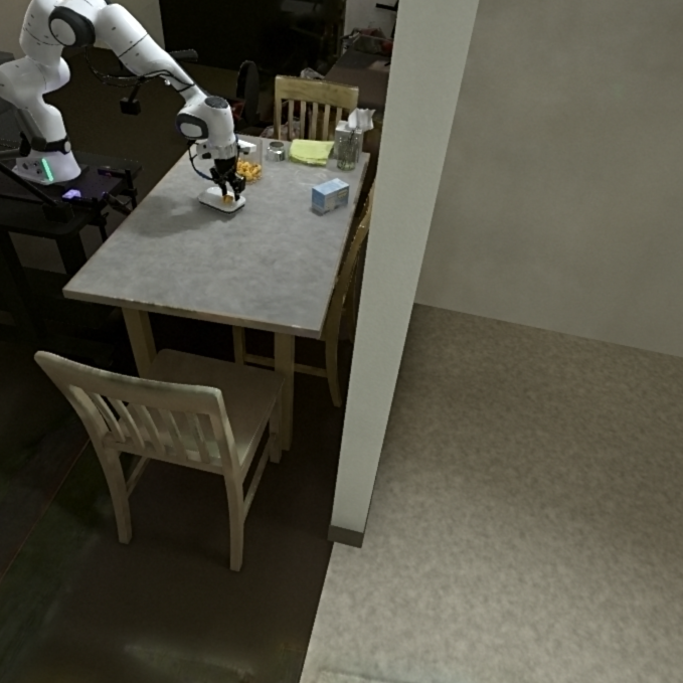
Query: Estimate the true distance between the blue tea box at pixel (332, 200) and the yellow green cloth at pixel (307, 153).
Result: 0.44m
Query: Estimate the true distance between the chair at pixel (192, 425) and the spot at (79, 648).
Result: 0.83m
Query: Estimate the true distance between the clear glass jar at pixel (344, 165) and the spot at (340, 672).
Result: 1.79m
Query: Estimate the true distance between the spot at (492, 661) and the spot at (243, 411).
Result: 1.06m
Query: Estimate the true distance between the spot at (290, 399) and the spot at (143, 299).
Result: 0.62m
Query: Of the blue tea box at pixel (332, 200) and the yellow green cloth at pixel (307, 153), which has the smaller depth?
Result: The blue tea box
